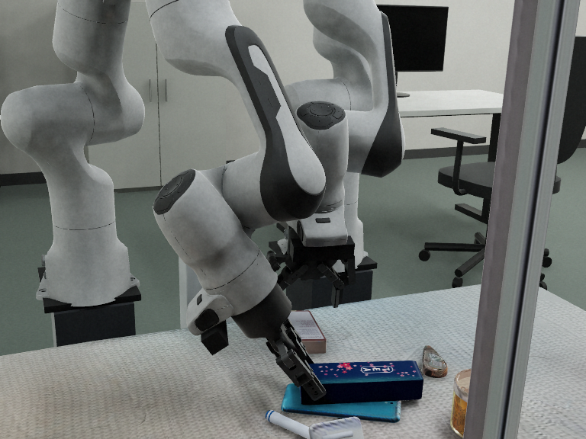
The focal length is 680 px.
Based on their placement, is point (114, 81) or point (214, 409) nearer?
point (214, 409)

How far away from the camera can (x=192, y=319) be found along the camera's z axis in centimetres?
86.4

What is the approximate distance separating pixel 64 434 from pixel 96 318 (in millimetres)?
385

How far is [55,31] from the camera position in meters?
1.08

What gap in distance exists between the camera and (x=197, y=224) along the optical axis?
812 mm

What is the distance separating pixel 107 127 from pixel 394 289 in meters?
2.08

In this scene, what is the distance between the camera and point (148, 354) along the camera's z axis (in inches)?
42.30

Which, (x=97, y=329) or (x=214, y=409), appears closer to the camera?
(x=214, y=409)

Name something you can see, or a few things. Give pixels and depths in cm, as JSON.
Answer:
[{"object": "dark blue box", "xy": [357, 374], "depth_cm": 94.9}, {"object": "blue smartphone", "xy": [392, 414], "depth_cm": 91.8}]

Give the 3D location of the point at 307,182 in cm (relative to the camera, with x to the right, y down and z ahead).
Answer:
(1.7, -4.5, 82.9)

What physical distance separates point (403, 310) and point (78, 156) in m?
0.63

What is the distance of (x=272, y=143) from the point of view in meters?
0.83

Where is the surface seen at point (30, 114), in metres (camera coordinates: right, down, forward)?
(-0.416, -0.167, 1.086)

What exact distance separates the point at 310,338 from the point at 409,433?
0.812 ft

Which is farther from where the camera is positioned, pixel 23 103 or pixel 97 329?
pixel 97 329

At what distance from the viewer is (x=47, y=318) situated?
106.21 inches

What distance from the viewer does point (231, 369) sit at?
1038 millimetres

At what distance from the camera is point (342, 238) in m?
0.97
